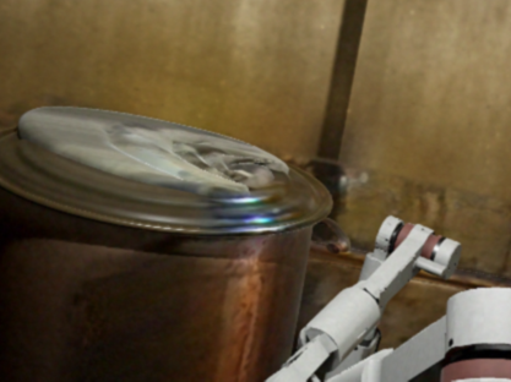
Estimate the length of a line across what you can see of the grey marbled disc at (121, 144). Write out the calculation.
Actual size: about 30.8 cm
Opposite edges: (18, 122), (274, 177)
Size in pixels = sqrt((274 - 18)^2 + (177 - 122)^2) = 262 px
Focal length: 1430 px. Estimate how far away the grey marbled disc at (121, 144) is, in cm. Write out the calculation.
Distance = focal length * actual size / size in pixels = 1430 * 30.8 / 262 = 168.1 cm
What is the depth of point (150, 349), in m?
1.498
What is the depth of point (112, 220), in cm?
145.5
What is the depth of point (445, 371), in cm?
104.3
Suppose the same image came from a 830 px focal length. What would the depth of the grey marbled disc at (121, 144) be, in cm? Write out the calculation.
Distance = focal length * actual size / size in pixels = 830 * 30.8 / 262 = 97.6 cm
